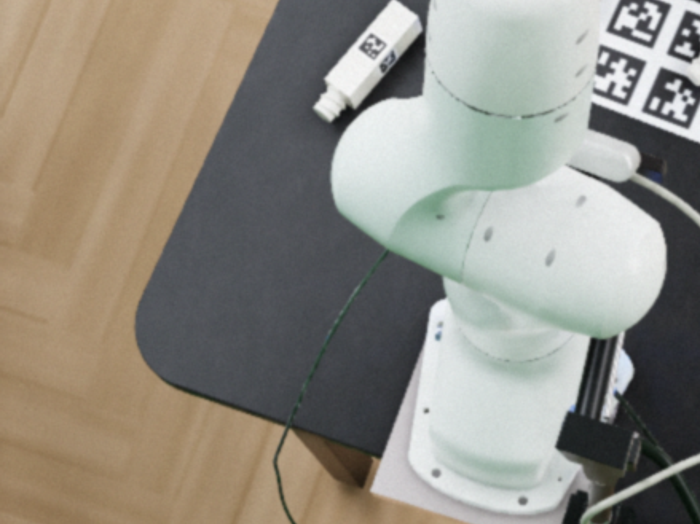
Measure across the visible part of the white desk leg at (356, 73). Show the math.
Physical span ≈ 12.8 cm
Edge pixels: (320, 116), (410, 11)
Span in pixels = sqrt((410 - 320)^2 + (116 - 11)^2) = 138 px
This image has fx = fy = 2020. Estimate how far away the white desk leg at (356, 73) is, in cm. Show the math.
Depth = focal length * physical span / span in pixels = 2020 * 12.8 / 138 = 187.4 cm
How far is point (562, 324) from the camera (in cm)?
144.1
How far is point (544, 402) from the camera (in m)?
1.683
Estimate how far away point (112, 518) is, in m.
2.550
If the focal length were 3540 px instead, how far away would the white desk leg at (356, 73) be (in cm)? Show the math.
Depth = focal length * physical span / span in pixels = 3540 * 12.8 / 138 = 328.3 cm
